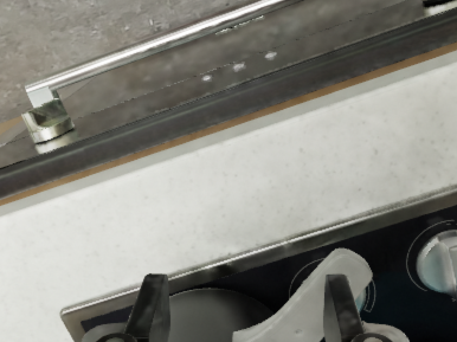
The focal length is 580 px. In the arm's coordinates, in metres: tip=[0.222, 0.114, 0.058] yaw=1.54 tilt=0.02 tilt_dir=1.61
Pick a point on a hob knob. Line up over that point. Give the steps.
Hob knob: pixel (441, 255)
Spot straight below the gripper: (243, 162)
Error right in the picture ≈ 0.117 m
Error up in the picture ≈ -0.053 m
Picture right, in the arm's axes = (cos(yaw), sin(yaw)) = (cos(1.54), sin(1.54)) = (0.031, 1.000)
Picture up, in the arm's axes = (-sin(yaw), cos(yaw)) = (-1.000, 0.031)
Move = error right · picture right + error up · picture up = 0.117 · (0.031, 1.000) + (-0.053) · (-1.000, 0.031) = (0.057, 0.115) m
New position = tip + move = (0.222, 0.114) + (0.057, 0.115) = (0.279, 0.229) m
Length of the move = √(0.057² + 0.115²) = 0.128 m
Lined up before the move (within 0.02 m)? 0.128 ≥ 0.02, so no
